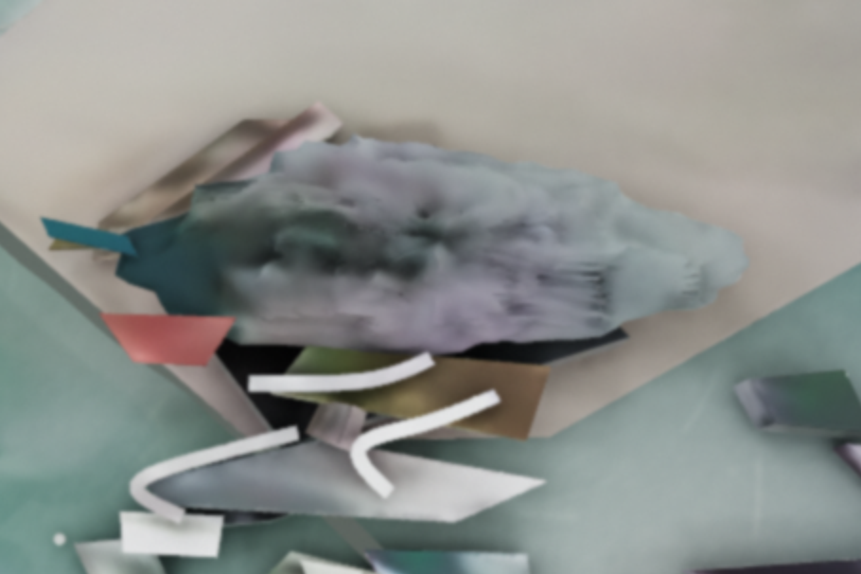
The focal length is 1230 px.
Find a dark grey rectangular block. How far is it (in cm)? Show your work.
Location: (801, 404)
Opposite edges: (800, 373), (806, 433)
Size in pixels = sqrt((806 - 800)**2 + (433 - 373)**2) = 60 px
Physical size ~ 3.4 cm
Distance from the camera = focal length * physical size / size in pixels = 1230 * 3.4 / 60 = 69.7 cm
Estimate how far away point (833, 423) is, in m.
0.66
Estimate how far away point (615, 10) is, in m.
0.74
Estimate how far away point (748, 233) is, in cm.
71.1
